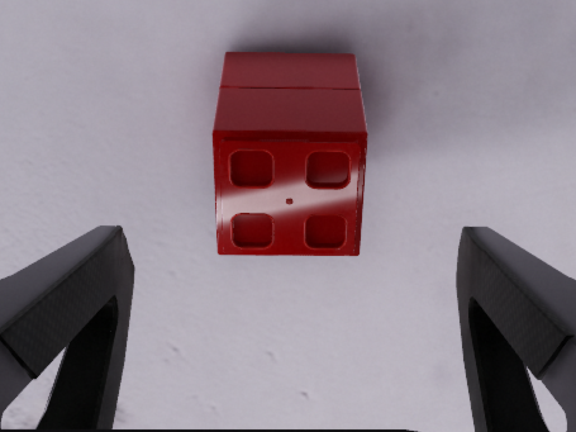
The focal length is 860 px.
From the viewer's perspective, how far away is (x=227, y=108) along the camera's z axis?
178 millimetres

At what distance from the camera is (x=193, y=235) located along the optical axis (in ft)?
0.77

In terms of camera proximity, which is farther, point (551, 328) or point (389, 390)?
point (389, 390)

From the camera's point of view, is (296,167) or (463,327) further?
(296,167)

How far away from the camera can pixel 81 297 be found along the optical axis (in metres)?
0.13

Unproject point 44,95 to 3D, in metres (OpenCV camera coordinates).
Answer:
(-0.059, -0.029, 0.210)

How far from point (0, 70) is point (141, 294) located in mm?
74

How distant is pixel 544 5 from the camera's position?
19.7 centimetres

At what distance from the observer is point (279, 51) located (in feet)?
0.67

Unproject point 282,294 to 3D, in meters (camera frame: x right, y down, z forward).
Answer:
(-0.001, 0.022, 0.245)

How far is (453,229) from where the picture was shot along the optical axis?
0.762 ft

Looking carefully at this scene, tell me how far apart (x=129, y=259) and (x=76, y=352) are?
2.2 centimetres

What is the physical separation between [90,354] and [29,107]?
0.09 meters

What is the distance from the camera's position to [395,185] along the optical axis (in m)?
0.22

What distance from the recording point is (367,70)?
0.676 ft
